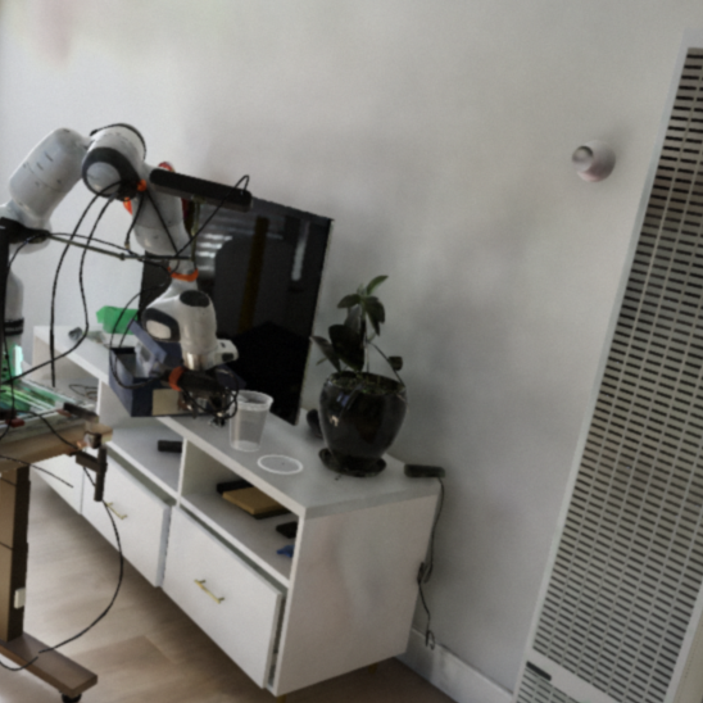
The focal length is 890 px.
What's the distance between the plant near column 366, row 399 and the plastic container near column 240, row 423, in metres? 0.35
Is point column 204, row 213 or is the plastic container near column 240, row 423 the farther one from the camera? point column 204, row 213
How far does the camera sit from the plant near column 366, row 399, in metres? 2.19
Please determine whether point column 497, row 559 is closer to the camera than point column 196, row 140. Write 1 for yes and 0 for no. 1
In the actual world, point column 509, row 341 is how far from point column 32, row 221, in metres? 1.17
